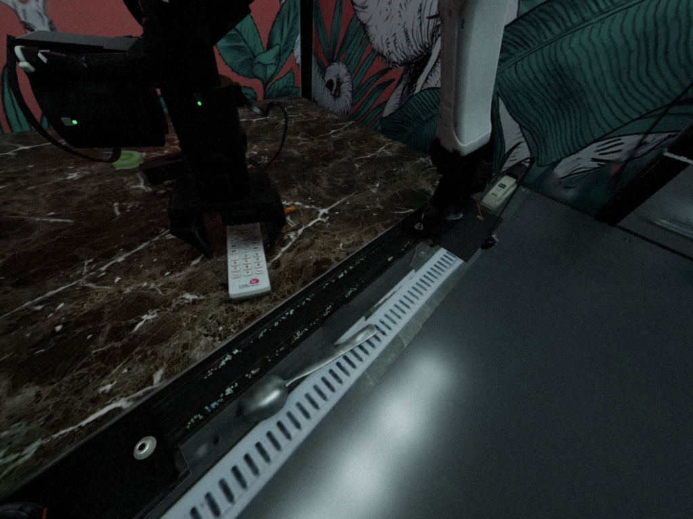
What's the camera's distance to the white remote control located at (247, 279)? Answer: 30.2 cm
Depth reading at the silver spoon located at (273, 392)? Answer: 22.8 cm
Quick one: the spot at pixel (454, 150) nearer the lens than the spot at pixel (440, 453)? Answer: nope
